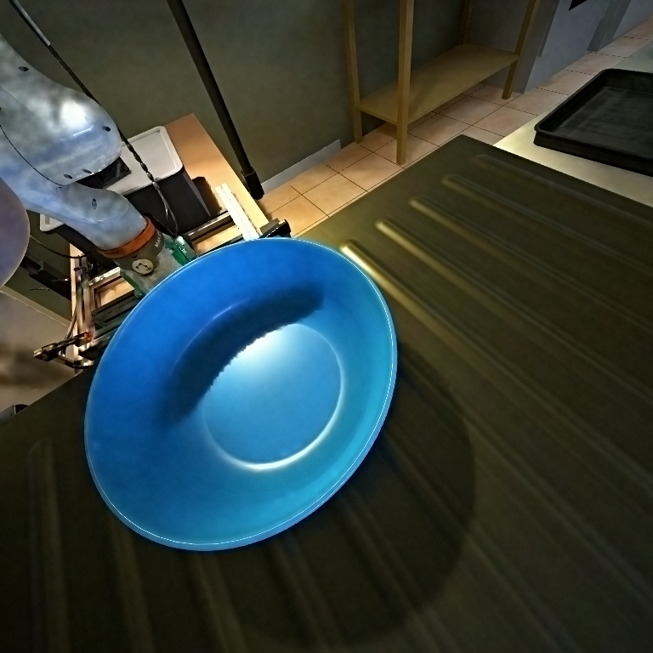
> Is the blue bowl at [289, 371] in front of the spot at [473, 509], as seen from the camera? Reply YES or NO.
NO
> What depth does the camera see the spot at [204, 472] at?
Around 4.6 inches
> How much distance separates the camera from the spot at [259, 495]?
Around 4.2 inches
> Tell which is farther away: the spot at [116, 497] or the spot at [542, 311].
The spot at [542, 311]
